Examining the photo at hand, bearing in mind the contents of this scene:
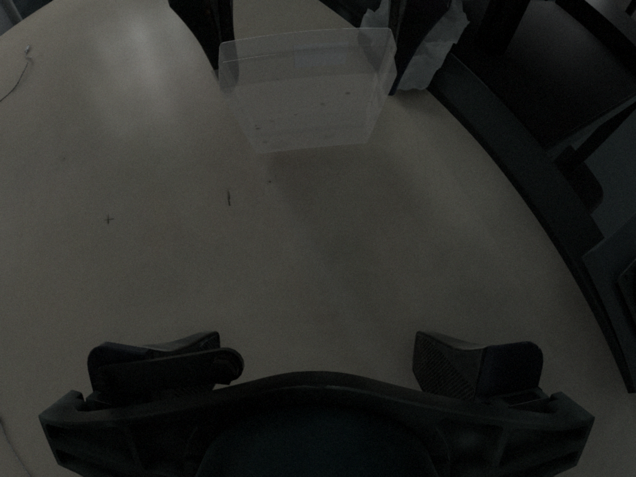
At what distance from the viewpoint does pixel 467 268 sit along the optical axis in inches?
8.86

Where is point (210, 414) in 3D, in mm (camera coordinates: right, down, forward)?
(-23, 38, 61)

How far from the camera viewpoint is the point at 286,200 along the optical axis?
0.242 meters

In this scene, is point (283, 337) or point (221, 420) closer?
point (221, 420)

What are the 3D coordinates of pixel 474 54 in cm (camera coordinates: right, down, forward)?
(17.7, -20.8, 30.5)

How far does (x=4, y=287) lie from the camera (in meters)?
0.205

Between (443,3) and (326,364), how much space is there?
0.704ft

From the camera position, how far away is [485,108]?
27.6 centimetres

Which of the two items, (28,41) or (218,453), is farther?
(28,41)

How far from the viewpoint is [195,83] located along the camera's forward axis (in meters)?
0.292

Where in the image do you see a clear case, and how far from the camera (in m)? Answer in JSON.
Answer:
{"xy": [277, 113], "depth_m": 0.181}

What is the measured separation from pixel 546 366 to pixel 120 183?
0.375 m

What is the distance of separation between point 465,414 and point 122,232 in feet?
0.835

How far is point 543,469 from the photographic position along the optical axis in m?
0.067

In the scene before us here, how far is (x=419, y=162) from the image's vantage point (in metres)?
0.259

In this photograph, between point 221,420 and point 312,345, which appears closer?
point 221,420

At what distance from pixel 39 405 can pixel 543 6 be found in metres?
0.880

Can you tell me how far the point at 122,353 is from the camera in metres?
0.082
